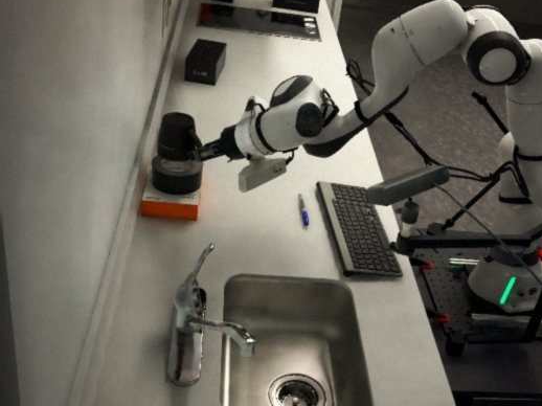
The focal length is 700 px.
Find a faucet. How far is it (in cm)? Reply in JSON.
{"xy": [186, 307], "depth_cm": 123.6}
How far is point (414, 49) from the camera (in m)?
1.34
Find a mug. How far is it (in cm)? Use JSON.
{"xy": [182, 138], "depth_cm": 155.4}
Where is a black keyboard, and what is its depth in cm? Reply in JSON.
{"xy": [352, 215], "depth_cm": 169.8}
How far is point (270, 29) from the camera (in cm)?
280.5
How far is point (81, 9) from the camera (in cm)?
86.6
